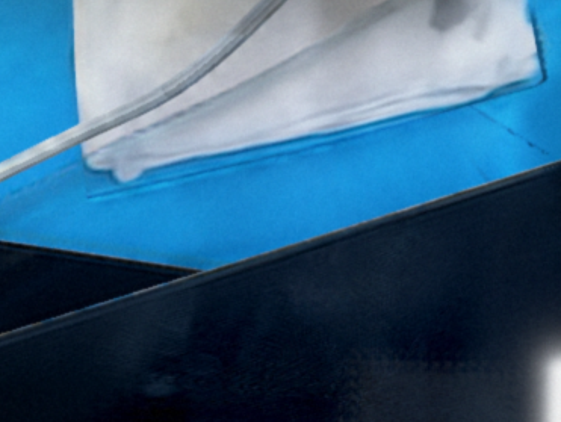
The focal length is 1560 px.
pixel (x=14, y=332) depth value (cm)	29.9
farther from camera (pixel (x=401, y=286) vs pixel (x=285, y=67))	pixel (x=285, y=67)
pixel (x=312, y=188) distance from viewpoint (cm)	33.8
